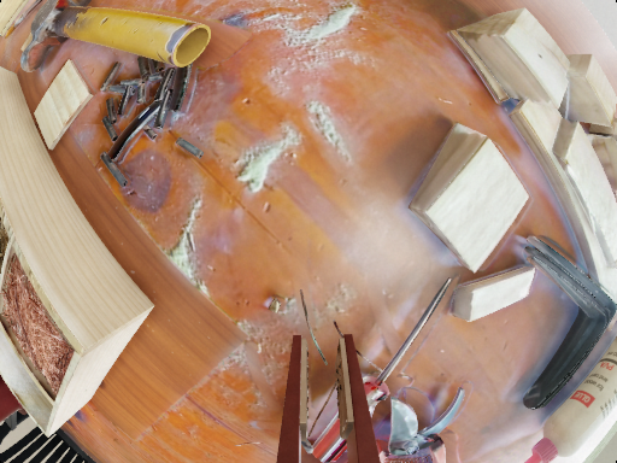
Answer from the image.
Camera-to-spot at 158,46 range? I need it in centimeters.
10.1
does the spot at 304,359 sit closer to the lens than the angle bracket at 560,270 does
(yes/no)
Yes
Give me the range from the camera to the spot at 36,212. I need it in centimeters.
9.0
Length of the straight line joining the spot at 480,173 and the light wood block at 482,183? I need it in centimeters.
0.6
Say which is nearer to the lens: the wooden compartment box at 83,309 or the light wood block at 482,183.
wooden compartment box
What's the distance to the spot at 571,220 from the camera position? I need it in centimeters.
12.7
